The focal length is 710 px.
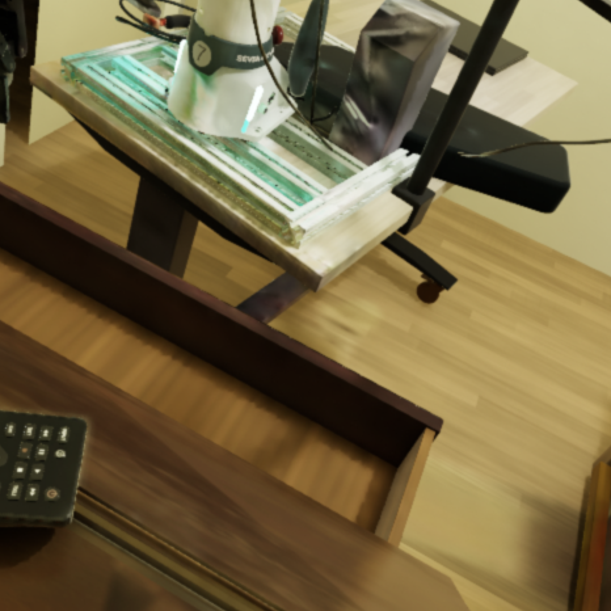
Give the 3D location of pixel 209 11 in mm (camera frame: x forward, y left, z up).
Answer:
(918, 129, 394)

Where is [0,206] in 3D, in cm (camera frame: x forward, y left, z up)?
(89.8, 39.8, 12.9)

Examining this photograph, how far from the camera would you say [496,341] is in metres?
2.241

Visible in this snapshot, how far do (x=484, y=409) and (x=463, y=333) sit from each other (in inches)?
11.42

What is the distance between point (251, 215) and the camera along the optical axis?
1006 millimetres

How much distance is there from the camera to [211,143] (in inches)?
42.88

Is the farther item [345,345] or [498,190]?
[345,345]

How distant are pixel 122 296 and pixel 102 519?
1.930 feet

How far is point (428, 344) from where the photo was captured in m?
2.136

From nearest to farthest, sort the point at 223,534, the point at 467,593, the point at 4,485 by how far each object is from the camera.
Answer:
the point at 4,485
the point at 223,534
the point at 467,593

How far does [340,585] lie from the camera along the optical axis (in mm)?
440

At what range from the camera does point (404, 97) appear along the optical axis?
1.074 metres

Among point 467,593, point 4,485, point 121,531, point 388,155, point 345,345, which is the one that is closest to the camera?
point 4,485

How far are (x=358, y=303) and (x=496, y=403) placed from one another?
487mm

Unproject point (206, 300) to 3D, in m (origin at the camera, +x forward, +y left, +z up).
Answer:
(0.865, 0.122, 0.006)

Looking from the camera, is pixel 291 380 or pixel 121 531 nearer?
pixel 121 531

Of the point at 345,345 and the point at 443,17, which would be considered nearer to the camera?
the point at 443,17

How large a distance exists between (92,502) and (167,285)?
529 millimetres

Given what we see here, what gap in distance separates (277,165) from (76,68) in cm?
36.1

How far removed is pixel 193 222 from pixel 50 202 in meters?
1.128

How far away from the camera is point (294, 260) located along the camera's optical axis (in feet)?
3.195

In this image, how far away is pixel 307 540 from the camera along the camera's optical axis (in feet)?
1.652

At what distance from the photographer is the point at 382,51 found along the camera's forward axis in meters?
1.040
